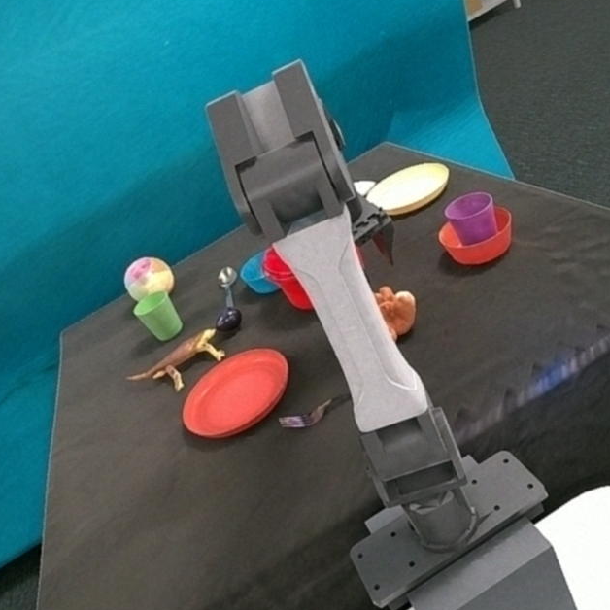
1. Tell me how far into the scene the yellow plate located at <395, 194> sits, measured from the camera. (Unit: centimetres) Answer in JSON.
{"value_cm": 130.6}
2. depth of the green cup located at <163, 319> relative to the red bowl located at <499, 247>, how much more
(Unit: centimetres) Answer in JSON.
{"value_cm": 24.7}
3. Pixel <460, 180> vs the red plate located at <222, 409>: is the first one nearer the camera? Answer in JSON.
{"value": false}
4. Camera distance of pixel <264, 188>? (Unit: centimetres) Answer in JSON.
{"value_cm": 47.8}
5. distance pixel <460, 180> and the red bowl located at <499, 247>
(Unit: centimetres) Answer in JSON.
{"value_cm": 33.2}
